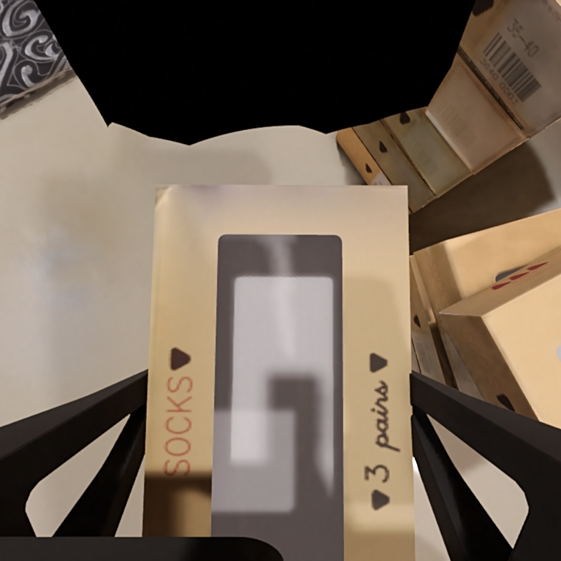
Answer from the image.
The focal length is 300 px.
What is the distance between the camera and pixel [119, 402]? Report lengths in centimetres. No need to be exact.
roughly 9 centimetres
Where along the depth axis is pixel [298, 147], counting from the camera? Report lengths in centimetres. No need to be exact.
roughly 27 centimetres
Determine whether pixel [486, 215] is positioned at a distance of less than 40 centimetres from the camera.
yes
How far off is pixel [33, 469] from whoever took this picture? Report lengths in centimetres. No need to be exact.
roughly 6 centimetres
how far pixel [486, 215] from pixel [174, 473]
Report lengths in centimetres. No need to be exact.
roughly 30 centimetres
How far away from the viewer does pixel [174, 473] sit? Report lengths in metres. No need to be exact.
roughly 0.10 metres
